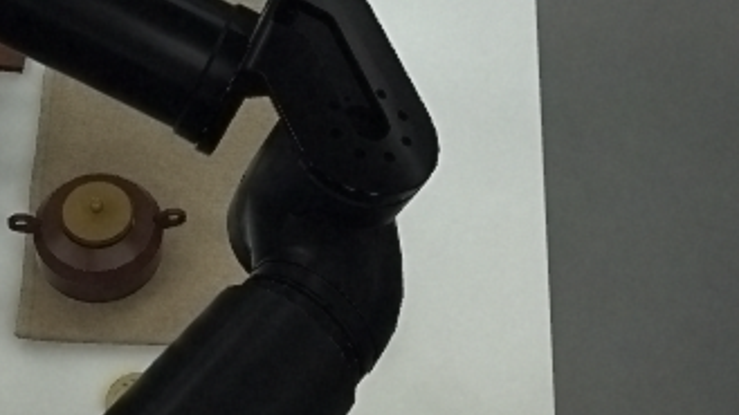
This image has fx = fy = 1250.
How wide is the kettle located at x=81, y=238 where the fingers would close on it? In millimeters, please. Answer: 120 mm
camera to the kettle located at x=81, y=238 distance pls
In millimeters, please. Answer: 1082 mm
